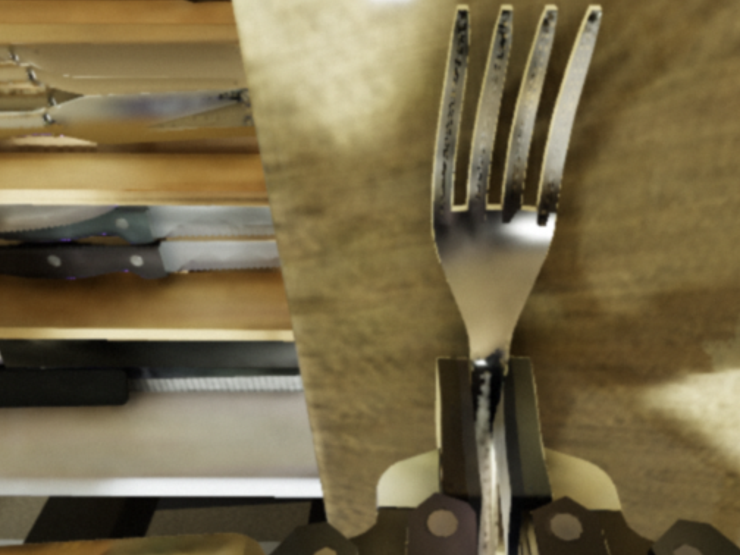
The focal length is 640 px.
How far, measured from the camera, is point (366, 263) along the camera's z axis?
13.5cm

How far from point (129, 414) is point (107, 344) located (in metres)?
0.048

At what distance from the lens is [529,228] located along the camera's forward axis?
0.122 metres

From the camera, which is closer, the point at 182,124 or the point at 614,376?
the point at 614,376

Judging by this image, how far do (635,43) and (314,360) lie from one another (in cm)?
9.6

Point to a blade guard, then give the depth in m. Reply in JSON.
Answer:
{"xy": [107, 383], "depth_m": 0.372}

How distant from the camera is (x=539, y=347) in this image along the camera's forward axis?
0.145 m

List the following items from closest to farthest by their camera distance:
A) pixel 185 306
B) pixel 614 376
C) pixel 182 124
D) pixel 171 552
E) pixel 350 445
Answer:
pixel 614 376 → pixel 350 445 → pixel 182 124 → pixel 185 306 → pixel 171 552

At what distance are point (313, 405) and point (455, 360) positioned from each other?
4.5cm

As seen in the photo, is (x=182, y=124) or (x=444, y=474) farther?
(x=182, y=124)

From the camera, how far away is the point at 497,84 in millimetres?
95

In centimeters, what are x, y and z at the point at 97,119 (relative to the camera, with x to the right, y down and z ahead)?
(-10.5, -6.2, 26.3)

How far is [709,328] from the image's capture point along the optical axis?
0.451 ft

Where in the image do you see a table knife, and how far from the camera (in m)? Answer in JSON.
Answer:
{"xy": [125, 116], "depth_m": 0.261}

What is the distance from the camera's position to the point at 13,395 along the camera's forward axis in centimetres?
37.8

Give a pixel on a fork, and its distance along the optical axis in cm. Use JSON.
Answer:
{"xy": [480, 281], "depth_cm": 12.6}

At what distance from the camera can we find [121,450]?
353 mm

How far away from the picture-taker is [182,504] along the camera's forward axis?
5.132ft

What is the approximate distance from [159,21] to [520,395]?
168 mm

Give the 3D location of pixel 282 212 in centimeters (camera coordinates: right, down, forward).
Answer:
(-1.7, -1.3, 13.0)
